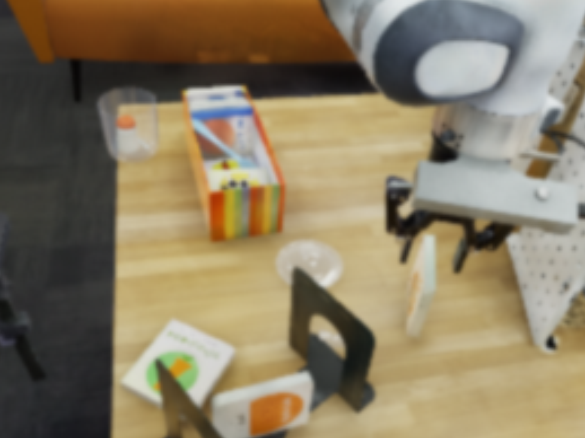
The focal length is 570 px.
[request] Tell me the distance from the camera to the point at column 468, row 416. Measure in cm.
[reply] 64.0
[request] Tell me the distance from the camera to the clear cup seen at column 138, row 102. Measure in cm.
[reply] 94.9
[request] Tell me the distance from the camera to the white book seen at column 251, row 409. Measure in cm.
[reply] 55.5
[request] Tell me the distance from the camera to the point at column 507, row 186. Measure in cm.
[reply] 46.5
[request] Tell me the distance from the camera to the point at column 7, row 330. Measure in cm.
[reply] 75.9
